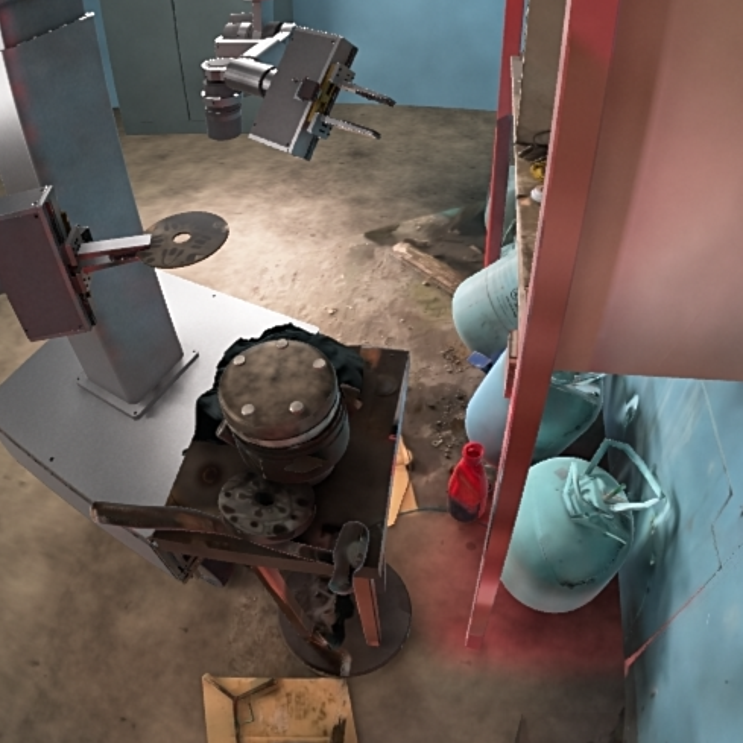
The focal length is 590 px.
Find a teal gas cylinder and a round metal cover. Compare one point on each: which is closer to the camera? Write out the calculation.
Teal gas cylinder: at (555, 518), depth ≈ 89.8 cm
Round metal cover: at (259, 389), depth ≈ 54.3 cm
Comparison: 54.3 < 89.8
Closer to the camera: round metal cover
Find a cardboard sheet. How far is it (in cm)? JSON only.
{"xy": [297, 714], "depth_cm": 88.2}
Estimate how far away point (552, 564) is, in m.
0.872
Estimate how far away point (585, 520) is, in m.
0.893
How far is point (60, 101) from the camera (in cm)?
61.4
